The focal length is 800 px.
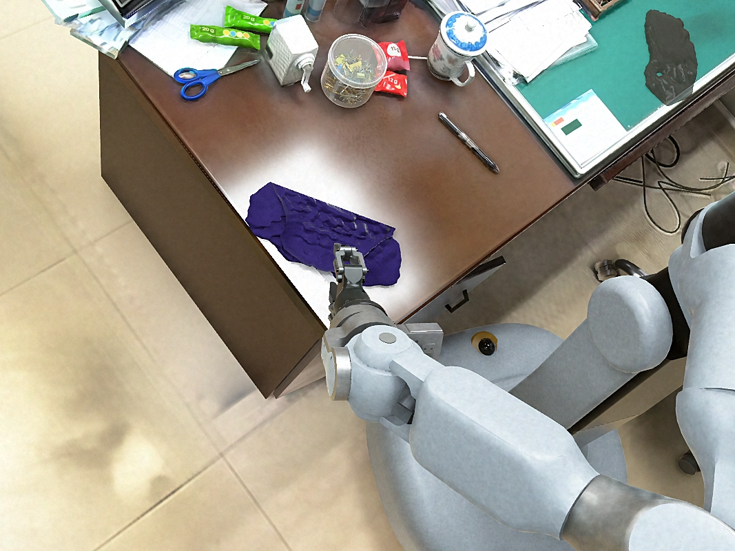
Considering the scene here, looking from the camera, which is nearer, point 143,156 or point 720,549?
point 720,549

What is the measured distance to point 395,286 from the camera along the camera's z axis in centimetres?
126.7

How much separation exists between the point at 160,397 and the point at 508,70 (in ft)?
3.456

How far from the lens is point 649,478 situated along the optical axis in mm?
2142

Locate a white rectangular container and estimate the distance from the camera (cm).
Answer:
(284,37), 125.9 cm

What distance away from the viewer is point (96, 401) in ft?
5.882

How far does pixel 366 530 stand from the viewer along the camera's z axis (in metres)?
1.872

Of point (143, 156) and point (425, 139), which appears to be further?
point (143, 156)

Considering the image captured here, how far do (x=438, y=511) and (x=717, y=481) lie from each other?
103.0cm

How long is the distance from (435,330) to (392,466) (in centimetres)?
86.2

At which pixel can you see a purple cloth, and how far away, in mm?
(274, 209), 1244 mm

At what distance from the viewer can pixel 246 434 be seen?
1.866 m

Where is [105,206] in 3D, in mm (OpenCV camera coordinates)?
(-649, -170, 1958)

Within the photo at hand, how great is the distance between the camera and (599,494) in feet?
2.313

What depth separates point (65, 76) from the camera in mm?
2047

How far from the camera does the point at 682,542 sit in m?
0.641

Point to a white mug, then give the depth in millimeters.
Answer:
(446,70), 1393 millimeters

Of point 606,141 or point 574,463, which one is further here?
point 606,141

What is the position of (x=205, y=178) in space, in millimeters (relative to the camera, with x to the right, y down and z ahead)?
(-254, -152, 1245)

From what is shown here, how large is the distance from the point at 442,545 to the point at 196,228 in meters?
0.829
